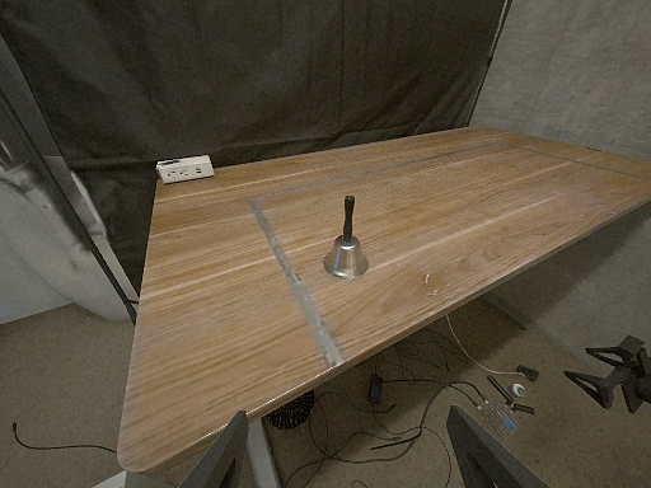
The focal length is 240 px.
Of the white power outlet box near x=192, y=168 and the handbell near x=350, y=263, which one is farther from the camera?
The white power outlet box.
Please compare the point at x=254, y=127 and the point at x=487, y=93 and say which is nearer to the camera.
The point at x=254, y=127.
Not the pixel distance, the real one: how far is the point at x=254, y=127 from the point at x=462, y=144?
32.2 inches.
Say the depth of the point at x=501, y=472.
2.9 inches.
